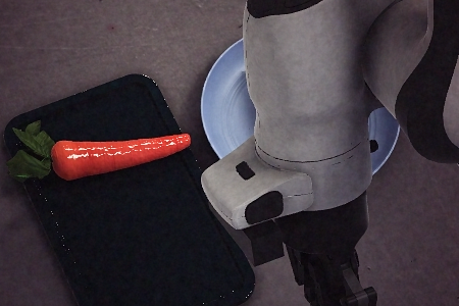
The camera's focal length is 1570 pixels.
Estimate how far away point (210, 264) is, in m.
1.490
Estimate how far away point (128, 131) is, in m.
1.554
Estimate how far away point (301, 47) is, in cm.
112.5
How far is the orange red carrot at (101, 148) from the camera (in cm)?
151.5
